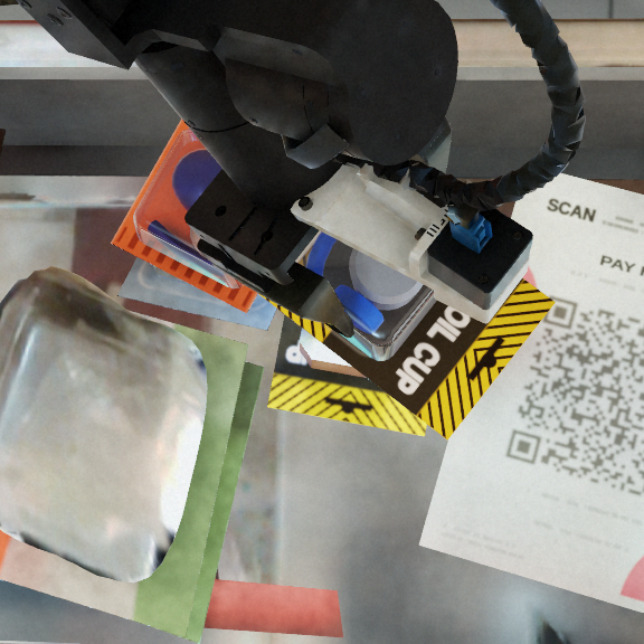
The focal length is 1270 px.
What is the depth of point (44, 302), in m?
0.62
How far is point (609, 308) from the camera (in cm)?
69.7
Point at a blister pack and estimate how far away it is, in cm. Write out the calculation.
Pixel: (106, 429)
Endpoints: (59, 598), (121, 306)
Span in pixels = sqrt((121 - 59)**2 + (598 - 306)**2) = 299 px
Actual span ~ 15.0 cm
Depth = focal length * actual span / span in pixels = 1270 * 15.0 / 299 = 63.7 cm
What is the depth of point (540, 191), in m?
0.71
